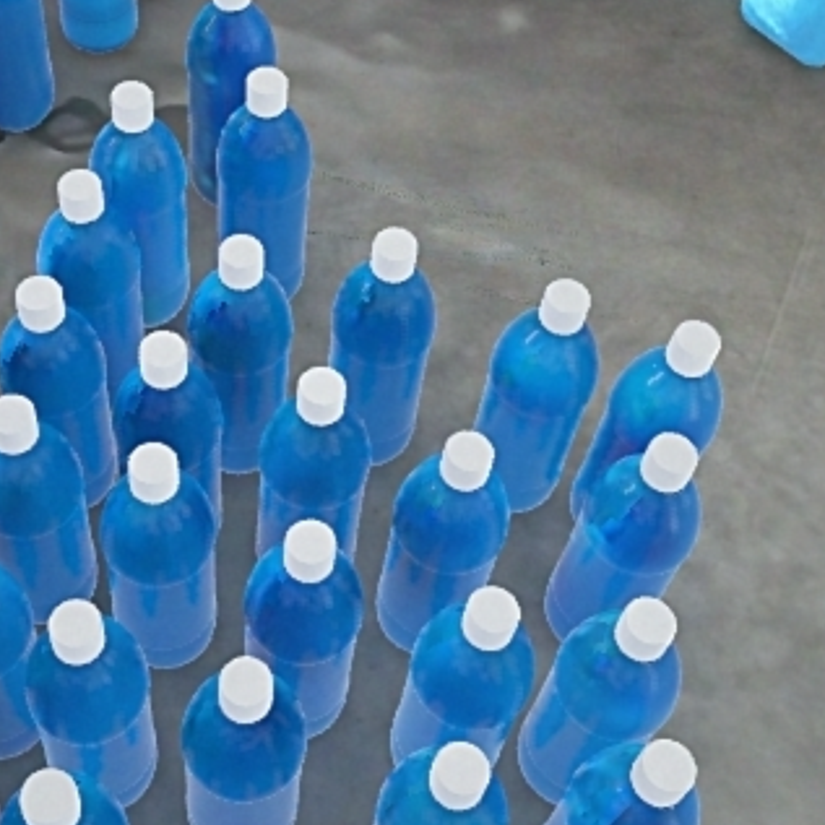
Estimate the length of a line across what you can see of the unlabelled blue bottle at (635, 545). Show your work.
True size ≈ 7.3 cm
Edge pixels: (577, 516), (679, 567)
Size in pixels = √((679 - 577)² + (567 - 516)²) = 114 px
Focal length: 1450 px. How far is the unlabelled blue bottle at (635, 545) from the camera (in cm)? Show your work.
Distance = focal length · true size / size in pixels = 1450 · 7.3 / 114 = 92.9 cm
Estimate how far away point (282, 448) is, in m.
0.958
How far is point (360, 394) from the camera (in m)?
1.089
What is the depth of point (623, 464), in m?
0.953
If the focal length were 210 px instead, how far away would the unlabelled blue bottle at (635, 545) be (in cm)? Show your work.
Distance = focal length · true size / size in pixels = 210 · 7.3 / 114 = 13.4 cm
